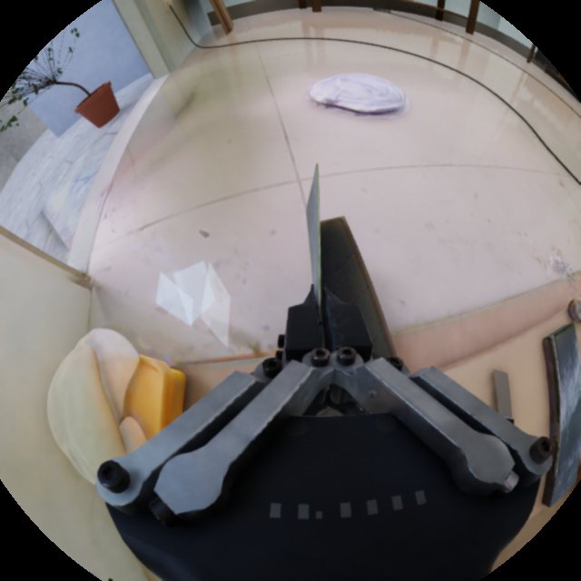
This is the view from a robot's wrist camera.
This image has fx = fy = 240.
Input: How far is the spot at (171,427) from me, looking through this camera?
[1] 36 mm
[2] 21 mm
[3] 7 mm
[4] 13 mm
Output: [1]
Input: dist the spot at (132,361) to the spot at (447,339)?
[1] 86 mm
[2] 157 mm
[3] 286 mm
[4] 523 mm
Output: [3]
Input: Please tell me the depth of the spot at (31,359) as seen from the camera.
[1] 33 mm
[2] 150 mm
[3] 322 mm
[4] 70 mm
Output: [2]
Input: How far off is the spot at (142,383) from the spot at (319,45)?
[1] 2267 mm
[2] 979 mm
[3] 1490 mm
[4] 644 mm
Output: [2]
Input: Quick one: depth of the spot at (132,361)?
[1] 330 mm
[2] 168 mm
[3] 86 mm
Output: [2]
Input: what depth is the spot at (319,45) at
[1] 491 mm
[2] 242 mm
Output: [1]
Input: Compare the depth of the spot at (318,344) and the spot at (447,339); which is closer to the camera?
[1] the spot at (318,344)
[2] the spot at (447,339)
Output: [1]
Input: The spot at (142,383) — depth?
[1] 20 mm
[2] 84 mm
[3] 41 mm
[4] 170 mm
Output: [4]
